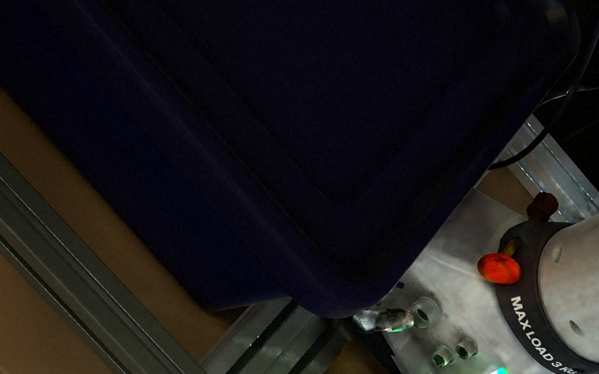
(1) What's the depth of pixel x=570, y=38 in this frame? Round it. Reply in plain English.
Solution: Along the camera's viewing axis, pixel x=570, y=38 is 101 centimetres out.
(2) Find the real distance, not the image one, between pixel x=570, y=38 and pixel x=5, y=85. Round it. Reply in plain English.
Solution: As the crow flies, pixel x=570, y=38 to pixel x=5, y=85 is 47 centimetres.
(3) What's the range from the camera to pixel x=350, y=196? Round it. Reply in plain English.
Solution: Seen from the camera, pixel x=350, y=196 lies at a depth of 85 centimetres.
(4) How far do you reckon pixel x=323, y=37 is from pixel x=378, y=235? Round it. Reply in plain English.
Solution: Pixel x=323, y=37 and pixel x=378, y=235 sit about 15 centimetres from each other.
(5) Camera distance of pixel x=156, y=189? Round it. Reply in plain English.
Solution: From the lens, pixel x=156, y=189 is about 88 centimetres away.
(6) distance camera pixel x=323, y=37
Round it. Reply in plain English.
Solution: The distance from the camera to pixel x=323, y=37 is 88 centimetres.
